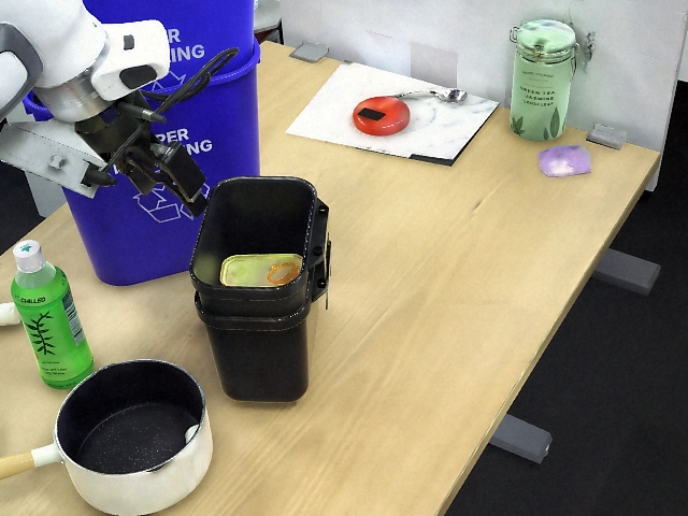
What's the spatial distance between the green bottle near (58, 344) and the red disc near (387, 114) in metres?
0.67 meters.

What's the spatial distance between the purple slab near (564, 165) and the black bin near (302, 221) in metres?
0.49 meters.

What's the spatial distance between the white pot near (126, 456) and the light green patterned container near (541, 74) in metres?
0.81 meters.

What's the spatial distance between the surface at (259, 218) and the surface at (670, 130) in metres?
1.69 meters.

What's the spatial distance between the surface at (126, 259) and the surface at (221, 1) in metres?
0.38 meters.

